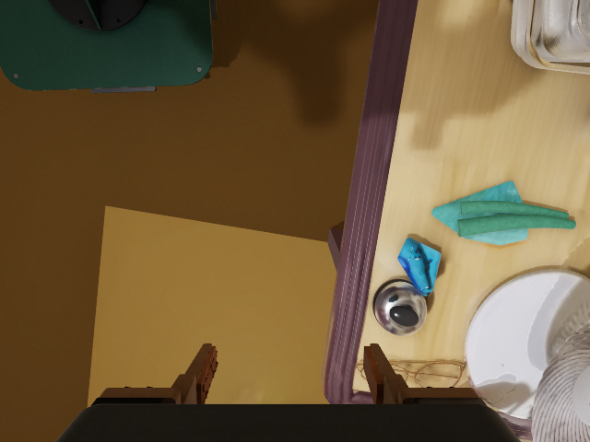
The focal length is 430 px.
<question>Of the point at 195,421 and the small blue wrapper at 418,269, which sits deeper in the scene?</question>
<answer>The small blue wrapper at 418,269.</answer>
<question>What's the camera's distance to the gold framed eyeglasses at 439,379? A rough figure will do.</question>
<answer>Approximately 60 cm.</answer>
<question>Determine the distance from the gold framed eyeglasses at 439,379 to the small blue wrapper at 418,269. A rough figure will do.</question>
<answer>Approximately 17 cm.</answer>
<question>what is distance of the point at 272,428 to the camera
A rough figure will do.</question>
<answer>Approximately 13 cm.</answer>
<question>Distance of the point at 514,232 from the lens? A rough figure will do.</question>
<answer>Approximately 57 cm.</answer>
